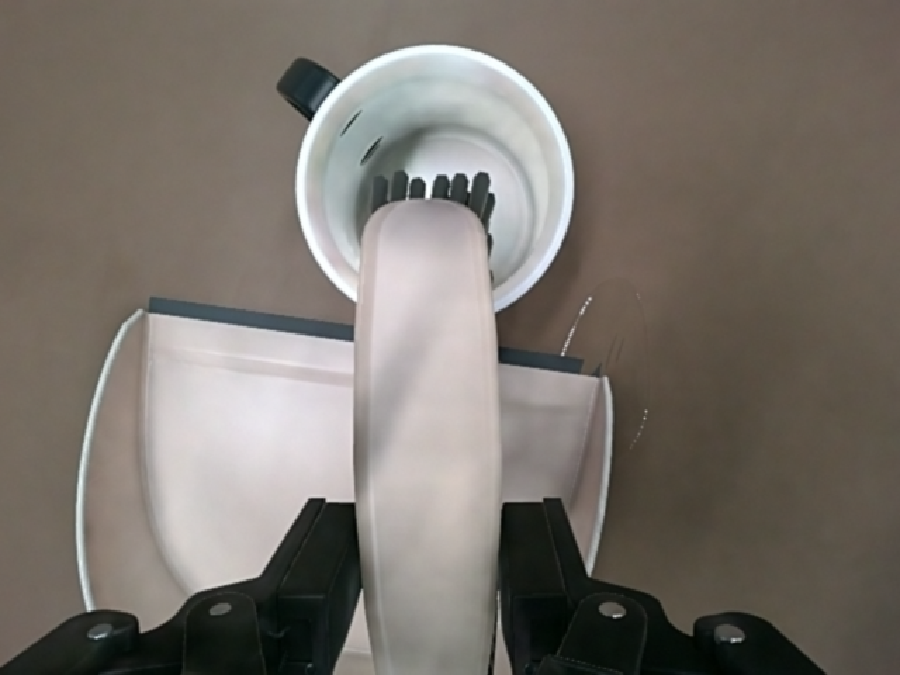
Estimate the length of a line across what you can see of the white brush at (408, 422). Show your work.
Actual span ≈ 3.5 cm
Endpoints: (352, 422), (500, 422)
Span in pixels = 500 - 352 = 148 px
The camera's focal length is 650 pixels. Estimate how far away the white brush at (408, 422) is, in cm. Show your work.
Depth = focal length · actual span / span in pixels = 650 · 3.5 / 148 = 15.4 cm
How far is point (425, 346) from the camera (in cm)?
15.4
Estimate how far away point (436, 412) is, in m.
0.152
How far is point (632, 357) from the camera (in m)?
0.305
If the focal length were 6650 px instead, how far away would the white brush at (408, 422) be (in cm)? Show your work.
Depth = focal length · actual span / span in pixels = 6650 · 3.5 / 148 = 157.3 cm
